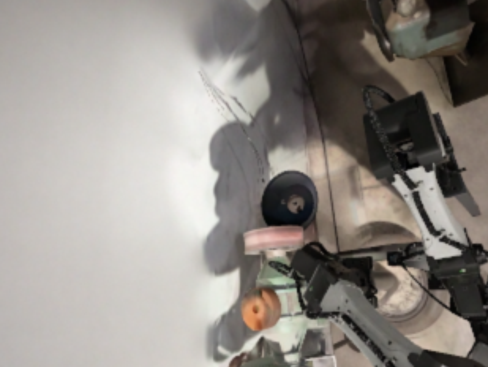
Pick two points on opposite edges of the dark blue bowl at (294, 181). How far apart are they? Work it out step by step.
Physical span ≈ 17.0 cm
Opposite edges: (262, 195), (317, 202)
Span in the image = √((317 − 262)² + (202 − 195)²) = 55 px
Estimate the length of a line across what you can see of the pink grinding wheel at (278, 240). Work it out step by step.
Physical span ≈ 14.3 cm
Opposite edges: (245, 243), (302, 238)
Span in the image = √((302 − 245)² + (243 − 238)²) = 57 px
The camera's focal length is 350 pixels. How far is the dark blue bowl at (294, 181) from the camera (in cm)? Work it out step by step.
Distance from the camera = focal length × physical span ÷ span in the image = 350 × 17.0 ÷ 55 = 108.2 cm
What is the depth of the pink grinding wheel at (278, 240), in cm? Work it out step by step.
Distance from the camera = focal length × physical span ÷ span in the image = 350 × 14.3 ÷ 57 = 87.8 cm
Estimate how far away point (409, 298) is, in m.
1.79
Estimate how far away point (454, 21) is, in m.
1.38
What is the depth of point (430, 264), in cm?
57.5
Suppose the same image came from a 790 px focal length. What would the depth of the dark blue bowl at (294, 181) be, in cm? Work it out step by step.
Distance from the camera = focal length × physical span ÷ span in the image = 790 × 17.0 ÷ 55 = 244.2 cm
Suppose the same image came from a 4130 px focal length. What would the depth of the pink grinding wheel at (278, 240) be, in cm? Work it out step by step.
Distance from the camera = focal length × physical span ÷ span in the image = 4130 × 14.3 ÷ 57 = 1036.1 cm
